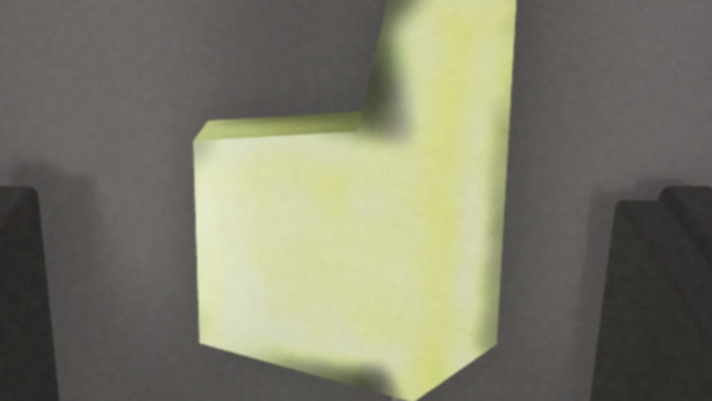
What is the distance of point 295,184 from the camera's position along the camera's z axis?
7.7cm

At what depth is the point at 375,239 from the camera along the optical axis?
7.8cm

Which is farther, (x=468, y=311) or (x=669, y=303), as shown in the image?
(x=468, y=311)

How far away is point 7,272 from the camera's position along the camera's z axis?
65 millimetres

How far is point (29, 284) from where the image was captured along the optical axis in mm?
69

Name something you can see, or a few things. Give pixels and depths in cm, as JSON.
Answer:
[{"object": "small yellow-green block", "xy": [417, 267], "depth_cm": 7.8}]

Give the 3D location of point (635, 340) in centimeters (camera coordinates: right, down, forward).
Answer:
(1.8, 0.9, 6.5)

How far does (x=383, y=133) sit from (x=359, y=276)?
1.2 cm

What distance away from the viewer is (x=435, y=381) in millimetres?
82

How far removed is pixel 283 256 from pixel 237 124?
0.036ft

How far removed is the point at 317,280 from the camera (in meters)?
0.080

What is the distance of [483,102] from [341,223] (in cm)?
1.4

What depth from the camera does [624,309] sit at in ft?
0.223

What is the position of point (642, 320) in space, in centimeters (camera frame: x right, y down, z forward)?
(1.8, 0.7, 6.4)

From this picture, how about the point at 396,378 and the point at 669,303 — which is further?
the point at 396,378

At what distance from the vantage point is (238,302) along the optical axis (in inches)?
3.20
